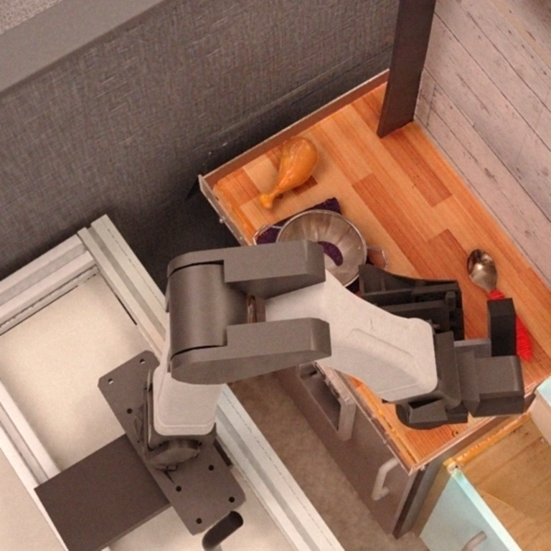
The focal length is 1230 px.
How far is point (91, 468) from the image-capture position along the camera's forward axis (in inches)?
51.07

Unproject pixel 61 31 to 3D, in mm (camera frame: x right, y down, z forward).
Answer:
(-204, -233, 1171)

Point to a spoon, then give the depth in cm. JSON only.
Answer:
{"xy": [486, 270], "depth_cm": 138.6}

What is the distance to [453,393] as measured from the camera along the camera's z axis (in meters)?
1.100

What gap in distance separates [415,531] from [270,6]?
33.89 inches

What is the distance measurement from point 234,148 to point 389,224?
0.246 m

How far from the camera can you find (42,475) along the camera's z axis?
4.355 feet

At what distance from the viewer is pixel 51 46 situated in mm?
1165

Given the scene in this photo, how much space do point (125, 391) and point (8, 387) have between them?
0.160 metres

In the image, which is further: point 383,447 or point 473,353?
point 383,447

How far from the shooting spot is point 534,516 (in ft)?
4.609

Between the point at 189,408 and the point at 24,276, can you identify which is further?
the point at 24,276

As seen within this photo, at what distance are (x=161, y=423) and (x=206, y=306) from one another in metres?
0.238

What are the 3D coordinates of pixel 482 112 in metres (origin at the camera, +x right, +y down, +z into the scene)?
(0.215, -0.170, 1.279)

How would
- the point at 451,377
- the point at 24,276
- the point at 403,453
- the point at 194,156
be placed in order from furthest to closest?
the point at 194,156 → the point at 24,276 → the point at 403,453 → the point at 451,377

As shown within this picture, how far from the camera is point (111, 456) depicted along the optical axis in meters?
1.302

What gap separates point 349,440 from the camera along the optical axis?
1.647 metres

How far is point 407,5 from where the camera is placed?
1193 millimetres
